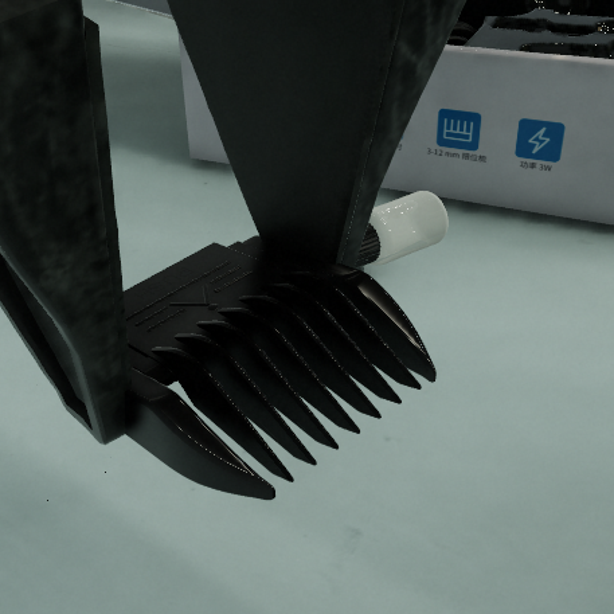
**Question:** How far does the camera sit from the small oil bottle @ x=407, y=214?
**Answer:** The depth is 348 millimeters.

**Question:** In this image, is the small oil bottle @ x=407, y=214 narrower than 50 millimeters? Yes or no?
**Answer:** Yes

**Question:** Now find how far the black guide comb @ x=265, y=297 is from the small oil bottle @ x=407, y=214.
**Answer:** I'd say 205 millimeters.

